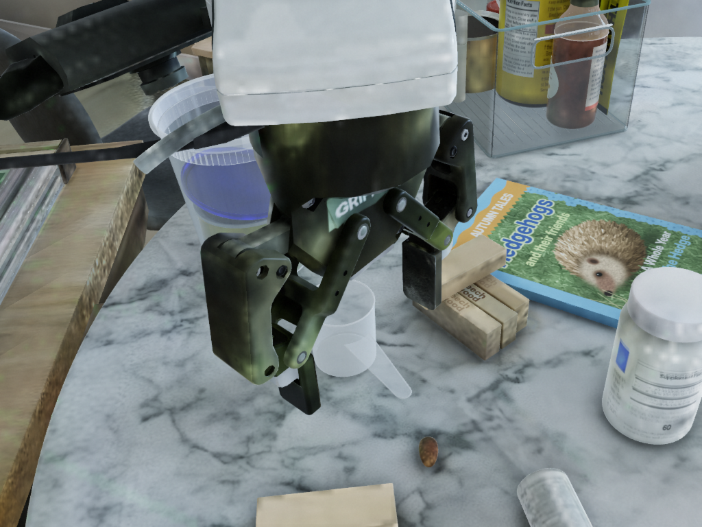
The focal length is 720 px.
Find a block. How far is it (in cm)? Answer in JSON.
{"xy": [513, 298], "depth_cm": 49.0}
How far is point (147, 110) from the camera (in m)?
1.463
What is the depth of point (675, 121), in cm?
71.5
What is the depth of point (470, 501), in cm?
40.0
